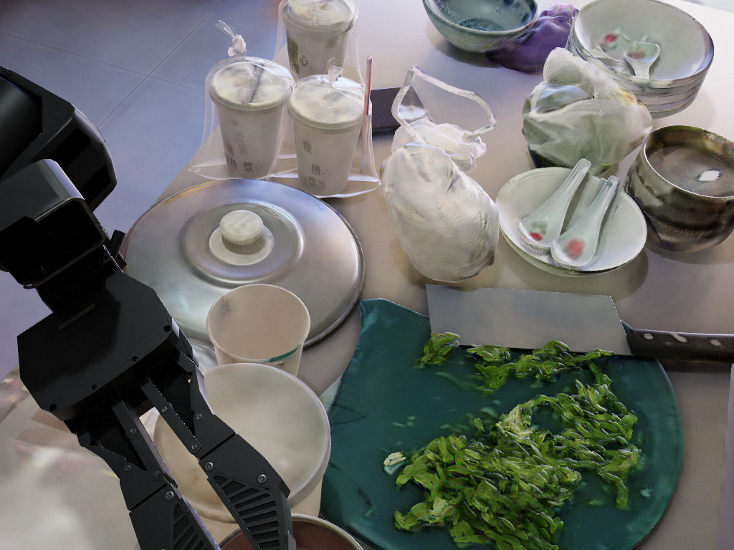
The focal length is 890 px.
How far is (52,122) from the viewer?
1.798 feet

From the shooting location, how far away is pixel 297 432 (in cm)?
61.6

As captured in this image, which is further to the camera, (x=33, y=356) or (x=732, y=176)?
(x=732, y=176)

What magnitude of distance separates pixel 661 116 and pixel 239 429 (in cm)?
66.7

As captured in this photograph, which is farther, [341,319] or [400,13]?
[400,13]

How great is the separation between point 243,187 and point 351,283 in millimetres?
157

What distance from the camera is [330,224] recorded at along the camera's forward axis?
0.878 meters

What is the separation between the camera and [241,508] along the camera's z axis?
43.1cm

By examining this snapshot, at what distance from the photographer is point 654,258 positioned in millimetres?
924

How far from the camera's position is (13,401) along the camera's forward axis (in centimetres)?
72.5

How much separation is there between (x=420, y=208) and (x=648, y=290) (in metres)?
0.261

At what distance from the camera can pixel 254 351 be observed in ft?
2.489

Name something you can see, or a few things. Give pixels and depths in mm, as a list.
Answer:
- chopped green vegetables (506, 470): 680 mm
- bagged white cup (259, 96): 866 mm

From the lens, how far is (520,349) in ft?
2.639

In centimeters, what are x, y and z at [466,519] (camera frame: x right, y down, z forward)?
(7.5, 18.5, 67.5)

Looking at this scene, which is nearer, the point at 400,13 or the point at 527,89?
the point at 527,89

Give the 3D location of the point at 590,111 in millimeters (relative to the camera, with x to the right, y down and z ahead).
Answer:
(240, -176, 957)

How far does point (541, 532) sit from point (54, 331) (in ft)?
1.301
